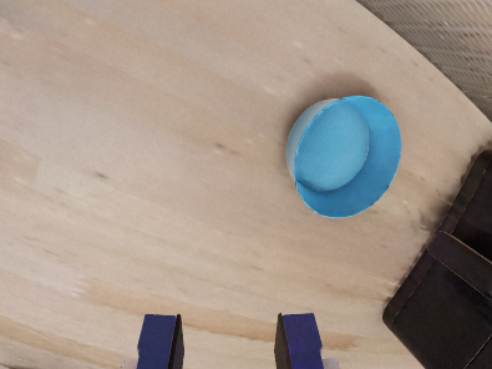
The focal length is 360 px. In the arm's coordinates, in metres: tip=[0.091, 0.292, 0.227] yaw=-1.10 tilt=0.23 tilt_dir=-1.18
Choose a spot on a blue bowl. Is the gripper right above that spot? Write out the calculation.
Blue bowl: at (341, 138)
Where the gripper would land: (169, 147)
Offset right in the image ≈ 0.172 m
Offset up in the image ≈ -0.002 m
Image right, in the arm's axes = (cos(yaw), sin(yaw)) = (cos(-1.10), sin(-1.10)) = (0.454, -0.891)
Image up, in the arm's axes = (-sin(yaw), cos(yaw)) = (0.891, 0.454)
Move = offset right * image right + offset up * image up = 0.172 * (0.454, -0.891) + (-0.002) * (0.891, 0.454) = (0.076, -0.154) m
New position = tip + move = (0.091, 0.292) + (0.076, -0.154) = (0.167, 0.138) m
Distance to move = sqrt(0.076^2 + (-0.154)^2) = 0.172 m
Lined up (within 0.02 m)? 0.172 >= 0.02, so no
